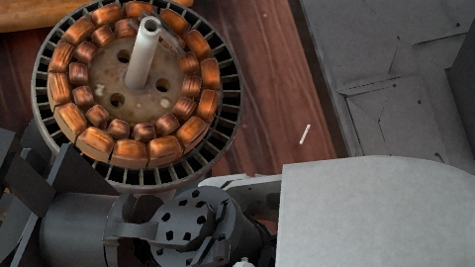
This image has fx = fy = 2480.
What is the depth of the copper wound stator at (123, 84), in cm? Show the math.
Physical size ≈ 12.6 cm
Endpoints: (47, 84), (220, 84)
Apparent size = 220 − 47 = 173 px
Depth = focal length × physical size / apparent size = 2480 × 12.6 / 173 = 180.6 cm
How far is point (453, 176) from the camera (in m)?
1.513
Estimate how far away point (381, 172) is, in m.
1.517
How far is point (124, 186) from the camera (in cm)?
178.5
